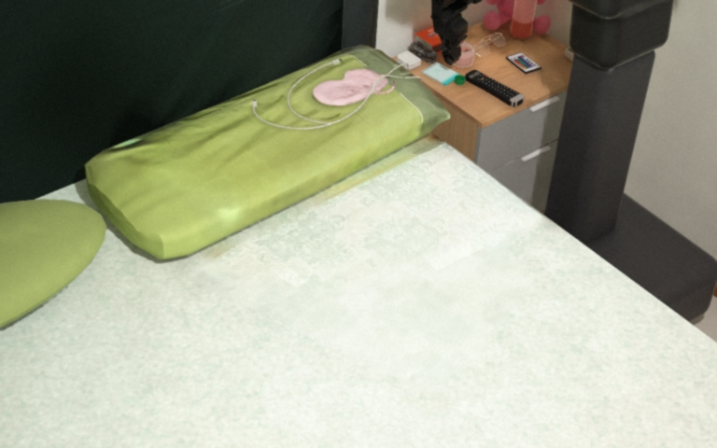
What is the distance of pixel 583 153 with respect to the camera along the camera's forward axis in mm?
3159

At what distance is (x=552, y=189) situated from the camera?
3319 millimetres

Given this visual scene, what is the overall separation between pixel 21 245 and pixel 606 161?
1485 millimetres

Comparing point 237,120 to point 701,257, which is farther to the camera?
point 701,257

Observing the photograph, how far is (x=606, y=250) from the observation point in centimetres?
334.7

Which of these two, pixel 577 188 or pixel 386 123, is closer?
pixel 386 123

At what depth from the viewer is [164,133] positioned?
2924 millimetres

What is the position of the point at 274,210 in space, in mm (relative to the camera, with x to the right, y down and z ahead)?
(-192, -31, 2814)

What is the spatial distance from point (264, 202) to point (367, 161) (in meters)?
0.31

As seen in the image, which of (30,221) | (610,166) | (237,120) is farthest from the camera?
(610,166)

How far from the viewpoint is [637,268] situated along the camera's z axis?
10.821 ft

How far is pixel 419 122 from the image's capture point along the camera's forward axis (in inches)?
119.27

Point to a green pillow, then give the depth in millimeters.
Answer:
(143, 185), 2750 millimeters

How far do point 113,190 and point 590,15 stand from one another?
117.7 cm

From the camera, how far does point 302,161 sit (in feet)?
9.35

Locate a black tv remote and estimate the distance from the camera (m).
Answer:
(487, 82), 3.438 m

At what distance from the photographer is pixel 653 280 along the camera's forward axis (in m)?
3.27

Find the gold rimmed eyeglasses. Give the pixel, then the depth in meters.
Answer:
(482, 47), 3.578 meters

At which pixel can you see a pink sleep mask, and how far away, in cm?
[359, 84], 305.7 cm

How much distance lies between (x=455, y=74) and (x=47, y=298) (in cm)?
142.9

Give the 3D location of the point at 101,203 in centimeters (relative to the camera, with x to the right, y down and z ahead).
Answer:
(-57.6, -4.5, 277.6)

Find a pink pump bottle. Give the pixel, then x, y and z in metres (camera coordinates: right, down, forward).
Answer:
[521,12], at (0.472, -0.613, 3.592)
